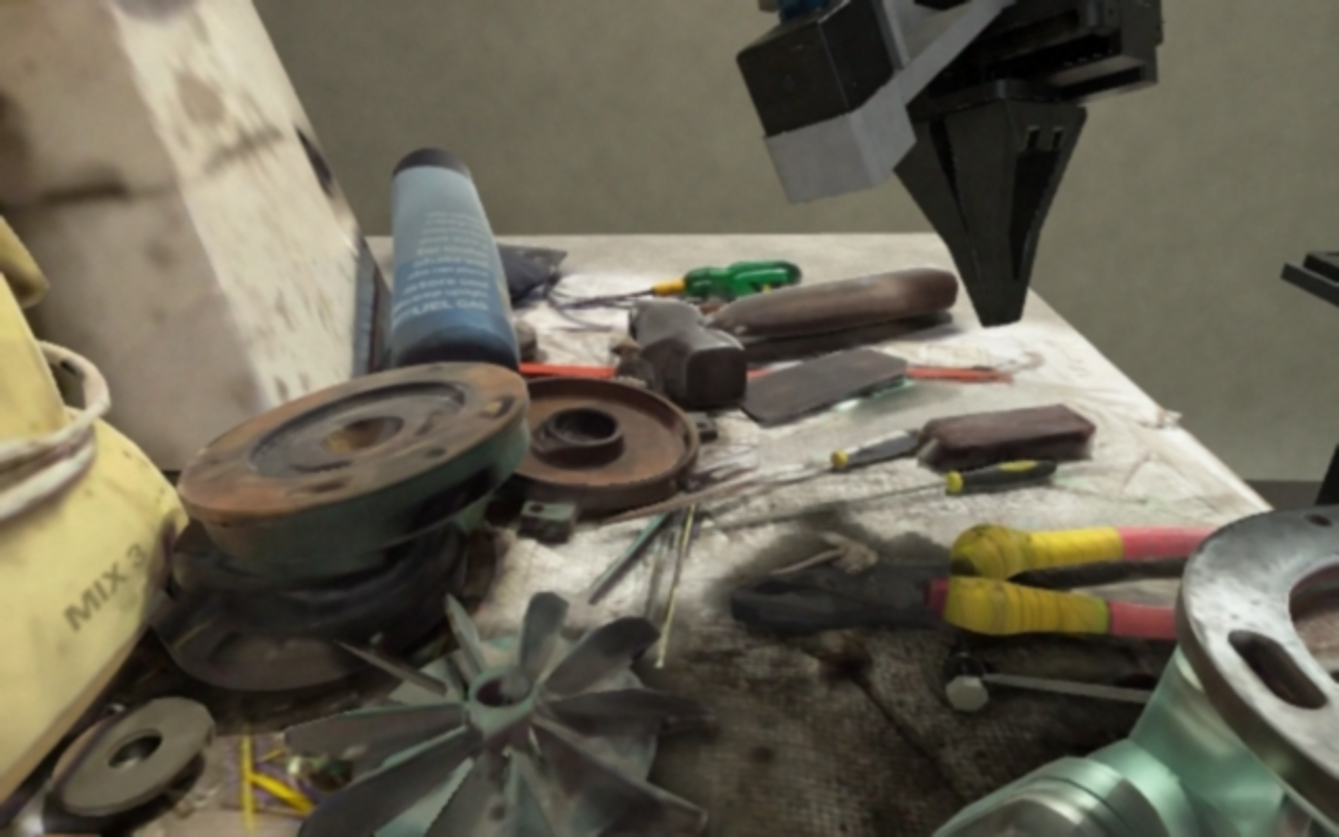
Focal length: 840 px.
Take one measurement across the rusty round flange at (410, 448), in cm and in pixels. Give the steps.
Physical span ≈ 10.9 cm
Opposite edges: (199, 519), (529, 409)
Span in the image = √((529 - 199)² + (519 - 409)²) = 348 px
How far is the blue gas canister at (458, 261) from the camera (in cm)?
46.3
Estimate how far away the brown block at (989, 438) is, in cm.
38.5
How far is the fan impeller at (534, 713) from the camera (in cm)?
23.2
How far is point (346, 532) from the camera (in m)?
0.261
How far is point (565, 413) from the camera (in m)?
0.394
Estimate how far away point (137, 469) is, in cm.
29.3
